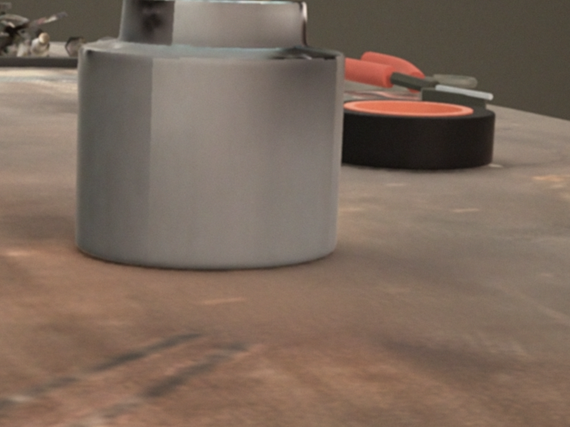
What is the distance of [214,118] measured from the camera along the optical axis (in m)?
0.383

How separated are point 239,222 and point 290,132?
2.7 centimetres

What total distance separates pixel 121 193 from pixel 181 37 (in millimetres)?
43

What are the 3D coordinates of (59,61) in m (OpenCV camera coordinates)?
(-0.145, -0.098, 0.975)

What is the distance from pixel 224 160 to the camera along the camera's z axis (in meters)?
0.385

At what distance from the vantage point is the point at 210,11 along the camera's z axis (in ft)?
1.274

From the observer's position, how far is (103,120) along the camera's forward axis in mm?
391

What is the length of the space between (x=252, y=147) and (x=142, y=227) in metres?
0.035

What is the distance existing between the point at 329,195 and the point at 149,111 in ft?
0.186

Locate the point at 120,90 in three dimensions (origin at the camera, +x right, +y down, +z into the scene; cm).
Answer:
(-4.2, -3.1, 38.6)

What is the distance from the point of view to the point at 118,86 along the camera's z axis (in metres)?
0.386

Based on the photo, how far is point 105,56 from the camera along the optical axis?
1.272ft

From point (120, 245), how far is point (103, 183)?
0.017 meters

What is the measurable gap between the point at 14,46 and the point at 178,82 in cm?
72.1

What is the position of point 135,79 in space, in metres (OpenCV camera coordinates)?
(-0.038, -0.034, 0.384)

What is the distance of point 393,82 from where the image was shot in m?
0.862

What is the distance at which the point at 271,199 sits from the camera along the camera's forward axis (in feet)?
1.287

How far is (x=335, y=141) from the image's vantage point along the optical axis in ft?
1.343
